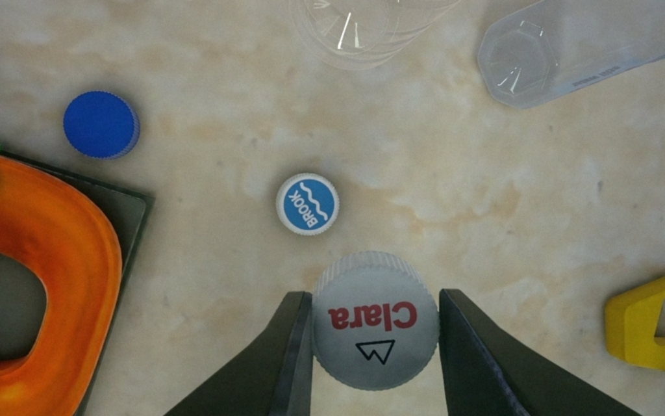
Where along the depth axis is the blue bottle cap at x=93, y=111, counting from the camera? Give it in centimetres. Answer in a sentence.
The blue bottle cap at x=93, y=111 sits about 22.1cm away.
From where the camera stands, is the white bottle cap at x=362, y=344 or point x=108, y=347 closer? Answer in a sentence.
The closer one is the white bottle cap at x=362, y=344.
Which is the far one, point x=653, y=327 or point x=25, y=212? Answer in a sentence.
I'd go with point x=653, y=327.
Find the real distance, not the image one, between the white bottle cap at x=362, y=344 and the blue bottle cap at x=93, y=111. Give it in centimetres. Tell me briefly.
17.3cm or so.
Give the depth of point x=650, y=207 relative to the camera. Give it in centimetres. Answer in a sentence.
Its depth is about 28.8cm.
